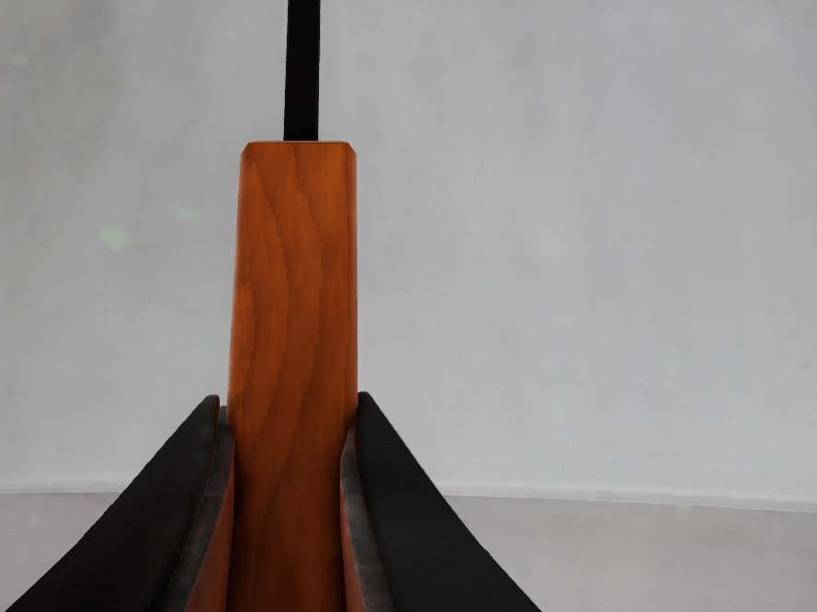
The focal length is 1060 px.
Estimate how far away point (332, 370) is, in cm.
11.3
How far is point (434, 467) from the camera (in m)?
0.219
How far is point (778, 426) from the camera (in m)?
0.222
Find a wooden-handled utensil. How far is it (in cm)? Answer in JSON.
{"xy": [289, 457], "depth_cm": 10.8}
